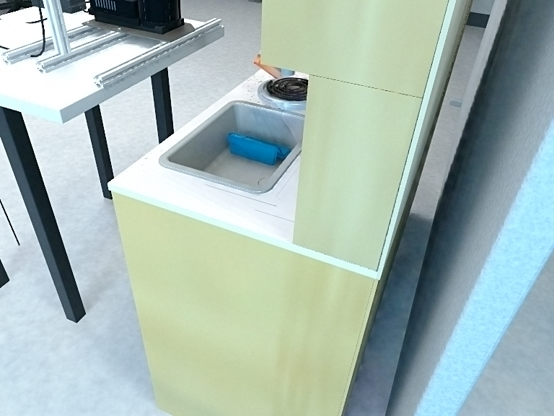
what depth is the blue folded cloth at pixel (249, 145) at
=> ~80.3 cm.
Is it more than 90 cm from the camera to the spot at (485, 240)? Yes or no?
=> No.
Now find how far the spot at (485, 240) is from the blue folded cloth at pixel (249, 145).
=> ~49.3 cm.
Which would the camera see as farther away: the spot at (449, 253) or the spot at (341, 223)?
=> The spot at (449, 253).
